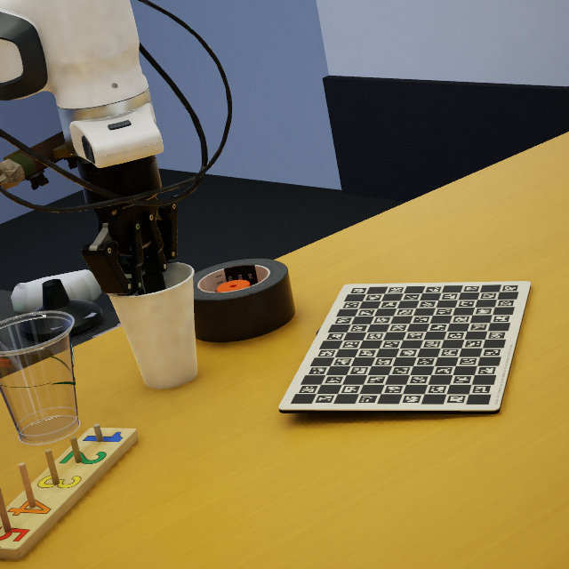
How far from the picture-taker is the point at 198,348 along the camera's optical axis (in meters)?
1.635

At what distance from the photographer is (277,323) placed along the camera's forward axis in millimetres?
1639

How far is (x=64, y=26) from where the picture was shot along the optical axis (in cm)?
141.1

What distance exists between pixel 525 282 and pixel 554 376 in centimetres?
22.8

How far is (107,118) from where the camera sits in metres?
1.437

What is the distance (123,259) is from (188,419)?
0.168 meters

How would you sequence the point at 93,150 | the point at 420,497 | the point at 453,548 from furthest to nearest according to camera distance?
the point at 93,150 > the point at 420,497 > the point at 453,548

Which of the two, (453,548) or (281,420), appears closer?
(453,548)

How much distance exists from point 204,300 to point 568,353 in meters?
0.388

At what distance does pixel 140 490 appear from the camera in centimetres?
135.1

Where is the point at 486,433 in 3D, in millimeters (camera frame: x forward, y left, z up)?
(1335, -172, -127)

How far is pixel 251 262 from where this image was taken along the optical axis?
67.11 inches

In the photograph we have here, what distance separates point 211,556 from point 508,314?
47.2 centimetres

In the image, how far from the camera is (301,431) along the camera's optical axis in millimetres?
1403

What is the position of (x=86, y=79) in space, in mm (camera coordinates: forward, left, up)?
(1429, 181, 187)

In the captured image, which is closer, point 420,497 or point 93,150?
point 420,497

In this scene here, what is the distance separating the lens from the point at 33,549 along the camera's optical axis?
1.285m
